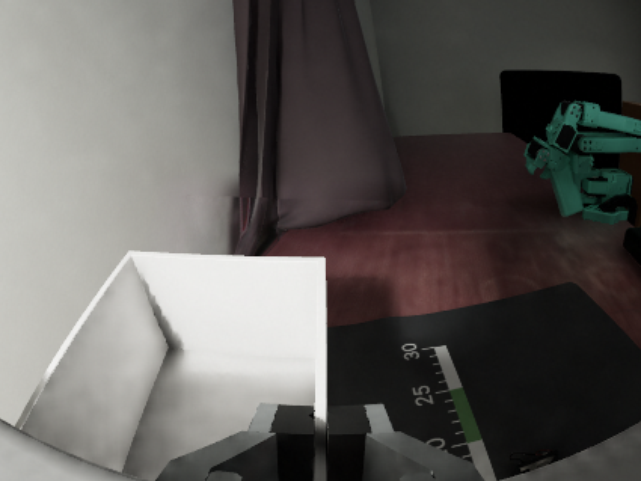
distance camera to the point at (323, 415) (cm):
7.4
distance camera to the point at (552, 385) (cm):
20.1
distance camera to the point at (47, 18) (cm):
15.6
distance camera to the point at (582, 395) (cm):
18.1
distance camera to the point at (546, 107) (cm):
97.2
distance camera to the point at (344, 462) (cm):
6.4
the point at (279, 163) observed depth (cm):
54.8
